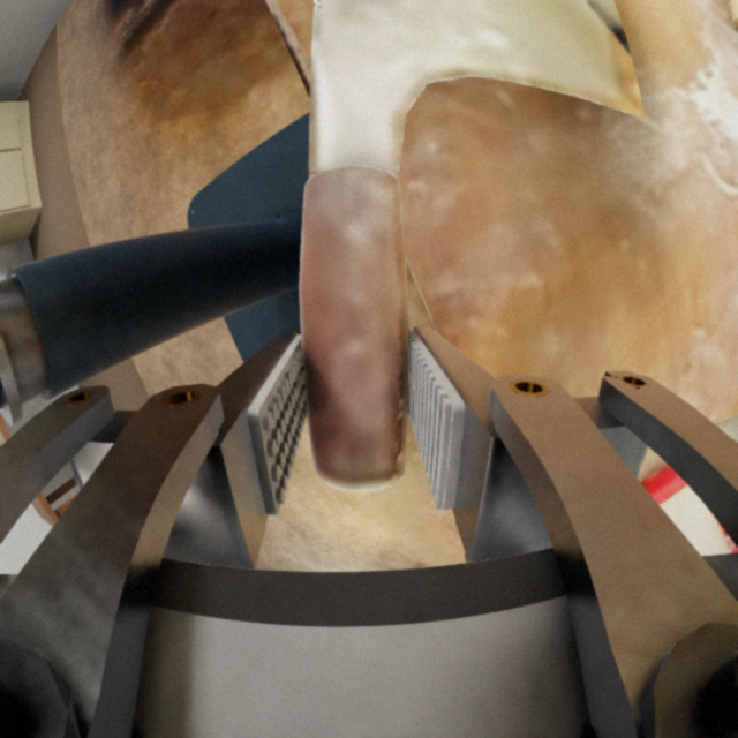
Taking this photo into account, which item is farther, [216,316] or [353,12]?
[216,316]

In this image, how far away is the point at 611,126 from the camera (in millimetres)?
103

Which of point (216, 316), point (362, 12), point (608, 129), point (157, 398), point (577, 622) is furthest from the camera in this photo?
point (216, 316)

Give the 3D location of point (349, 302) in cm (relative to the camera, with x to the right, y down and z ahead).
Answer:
(-0.5, -1.6, 8.5)

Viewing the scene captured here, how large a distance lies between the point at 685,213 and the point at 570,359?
89mm

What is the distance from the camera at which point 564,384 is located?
155 mm

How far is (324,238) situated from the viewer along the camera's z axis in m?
0.08

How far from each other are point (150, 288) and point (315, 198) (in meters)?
0.37

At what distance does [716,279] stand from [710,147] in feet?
0.20

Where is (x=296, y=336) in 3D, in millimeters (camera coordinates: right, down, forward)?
(-21, -9, 102)

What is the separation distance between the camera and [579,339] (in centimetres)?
14.5

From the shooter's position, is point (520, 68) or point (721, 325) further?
point (721, 325)

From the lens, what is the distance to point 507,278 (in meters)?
0.15

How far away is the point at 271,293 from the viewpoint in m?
0.63

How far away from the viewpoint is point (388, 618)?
2.0 cm

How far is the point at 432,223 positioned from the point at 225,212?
2.560 feet

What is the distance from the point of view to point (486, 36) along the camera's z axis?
66 millimetres
